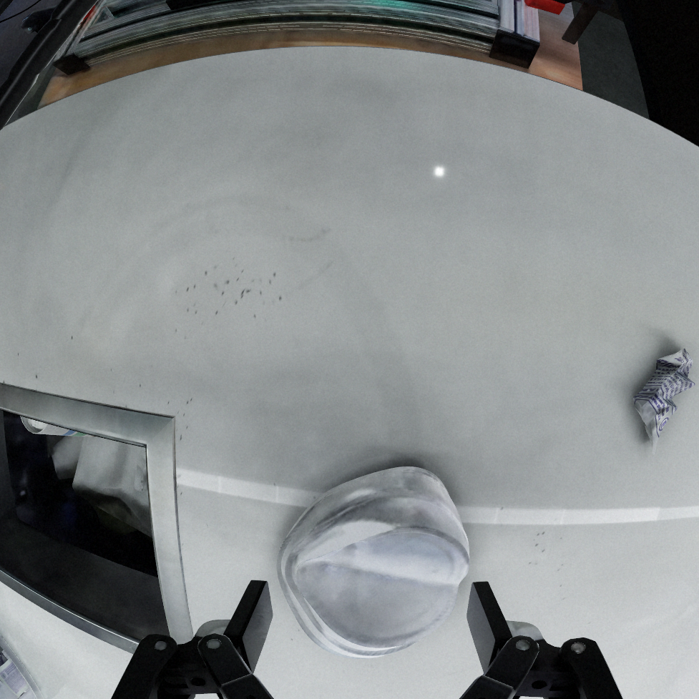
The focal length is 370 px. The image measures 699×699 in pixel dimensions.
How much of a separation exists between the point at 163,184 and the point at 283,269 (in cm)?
8.5

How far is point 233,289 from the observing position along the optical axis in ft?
0.533

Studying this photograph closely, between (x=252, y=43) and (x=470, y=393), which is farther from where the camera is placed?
(x=252, y=43)

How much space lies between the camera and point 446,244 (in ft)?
0.509

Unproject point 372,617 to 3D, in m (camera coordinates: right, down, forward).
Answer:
(0.008, 0.117, 0.134)

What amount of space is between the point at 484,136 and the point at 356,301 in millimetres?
103

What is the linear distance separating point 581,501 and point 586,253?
0.404 feet

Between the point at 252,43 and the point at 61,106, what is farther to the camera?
the point at 252,43

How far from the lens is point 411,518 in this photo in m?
0.132

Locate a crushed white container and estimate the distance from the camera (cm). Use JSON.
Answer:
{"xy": [393, 574], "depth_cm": 14.9}

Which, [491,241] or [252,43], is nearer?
[491,241]

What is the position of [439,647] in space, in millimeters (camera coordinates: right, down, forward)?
(48, 166, 157)

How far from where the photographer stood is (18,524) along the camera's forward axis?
256mm

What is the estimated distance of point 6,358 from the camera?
0.176m

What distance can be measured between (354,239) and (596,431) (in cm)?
14.5

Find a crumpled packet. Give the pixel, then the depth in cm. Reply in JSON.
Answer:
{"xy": [672, 382], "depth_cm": 13.1}

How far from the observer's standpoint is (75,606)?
18.5 cm

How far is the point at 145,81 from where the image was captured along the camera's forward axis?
0.546 feet

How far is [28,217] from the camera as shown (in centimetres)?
17.4
